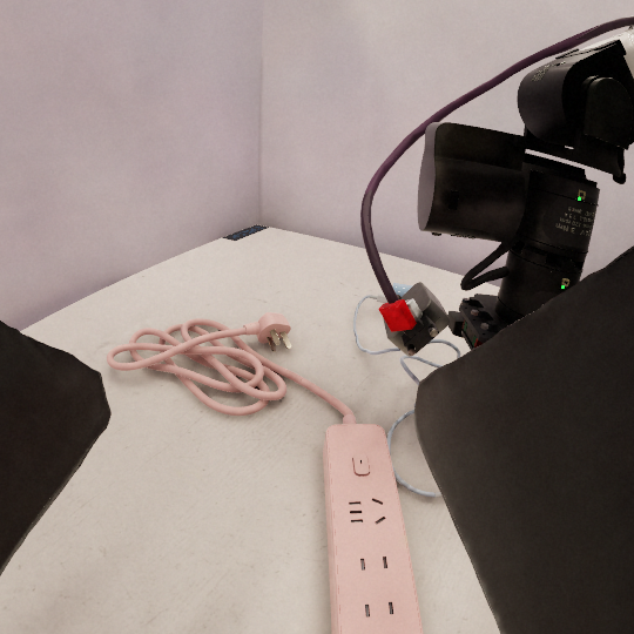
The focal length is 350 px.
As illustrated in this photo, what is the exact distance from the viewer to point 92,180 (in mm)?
424

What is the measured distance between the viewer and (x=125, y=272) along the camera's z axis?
533 mm

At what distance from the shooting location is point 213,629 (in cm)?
13.6

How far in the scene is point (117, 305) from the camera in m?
0.431

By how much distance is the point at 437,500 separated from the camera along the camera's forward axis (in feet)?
0.731

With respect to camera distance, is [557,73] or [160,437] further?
[160,437]

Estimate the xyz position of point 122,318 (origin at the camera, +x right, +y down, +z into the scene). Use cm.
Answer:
(-24.9, 0.2, 40.4)

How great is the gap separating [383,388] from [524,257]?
0.596ft

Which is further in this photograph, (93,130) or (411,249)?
(411,249)

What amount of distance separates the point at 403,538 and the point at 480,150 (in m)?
0.227

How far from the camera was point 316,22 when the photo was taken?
54.1 cm

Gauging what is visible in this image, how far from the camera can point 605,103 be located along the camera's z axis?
0.116m

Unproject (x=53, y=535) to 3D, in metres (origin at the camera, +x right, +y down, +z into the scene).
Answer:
(-0.181, 0.154, 0.161)

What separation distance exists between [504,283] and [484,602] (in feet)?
0.706

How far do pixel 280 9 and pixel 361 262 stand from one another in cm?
59.4

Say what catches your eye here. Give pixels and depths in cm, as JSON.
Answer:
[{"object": "pink power strip", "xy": [363, 572], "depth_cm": 15.5}]

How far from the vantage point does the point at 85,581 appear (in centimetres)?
14.1

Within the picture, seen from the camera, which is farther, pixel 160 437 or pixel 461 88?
pixel 461 88
